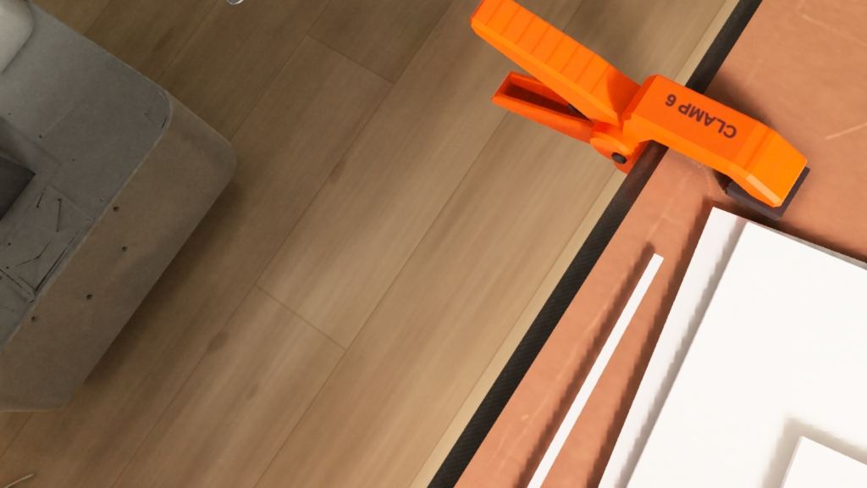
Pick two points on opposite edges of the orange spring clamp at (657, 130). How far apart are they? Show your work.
Actual size ~ 13.2 cm
Edge pixels: (508, 57), (794, 197)
Size in the image = sqrt((794 - 508)**2 + (197 - 57)**2) = 318 px
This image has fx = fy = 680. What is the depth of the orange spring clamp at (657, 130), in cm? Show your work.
Depth = focal length * actual size / size in the image = 680 * 13.2 / 318 = 28.2 cm
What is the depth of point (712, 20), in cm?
104.8
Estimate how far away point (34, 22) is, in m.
0.960
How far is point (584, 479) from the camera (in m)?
0.269
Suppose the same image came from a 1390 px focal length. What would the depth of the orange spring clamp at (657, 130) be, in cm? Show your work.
Depth = focal length * actual size / size in the image = 1390 * 13.2 / 318 = 57.7 cm
